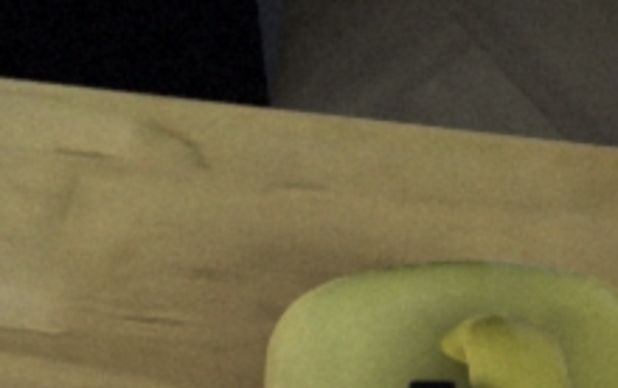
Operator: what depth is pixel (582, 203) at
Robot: 30.1 cm
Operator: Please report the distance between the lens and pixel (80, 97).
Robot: 31.4 cm
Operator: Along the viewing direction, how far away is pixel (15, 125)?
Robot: 31.2 cm
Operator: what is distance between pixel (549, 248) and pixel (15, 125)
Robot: 15.3 cm
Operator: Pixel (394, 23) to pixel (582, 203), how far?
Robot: 80.6 cm
